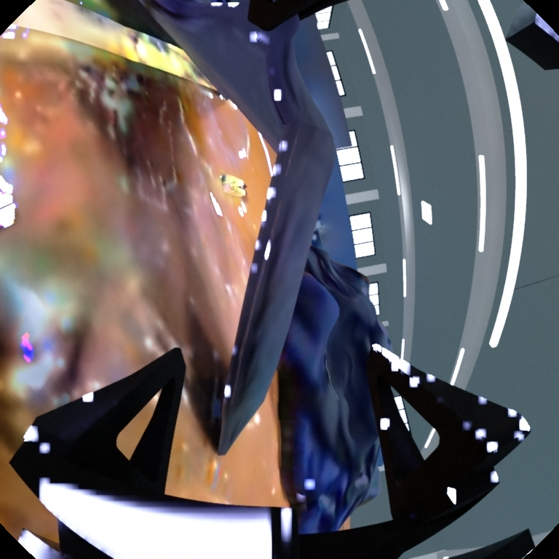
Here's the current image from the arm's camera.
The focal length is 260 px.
Q: From where the camera stands, is point (128, 502) or point (339, 461) closer? Tell me briefly.
A: Point (128, 502), it seems.
Q: Estimate how far from the lens point (327, 150) is. Tell me briefly.
A: Looks like 126 millimeters.
Q: Depth ordering question: point (351, 348) in front of point (330, 445) relative to the camera? Yes or no?
A: no
Q: Say which is nearer to the lens: point (369, 493) or point (307, 94). Answer in a sentence.
A: It's point (307, 94).
Q: I'd like to know the distance between point (327, 150) and point (307, 94). Tell me briefly.
A: Close to 35 millimeters.
